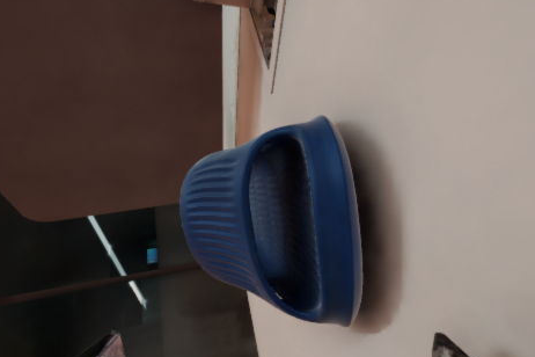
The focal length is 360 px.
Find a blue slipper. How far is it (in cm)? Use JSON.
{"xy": [287, 248], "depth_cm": 25.6}
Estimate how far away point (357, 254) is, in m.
0.141
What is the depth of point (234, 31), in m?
0.464
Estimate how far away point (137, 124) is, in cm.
49.2
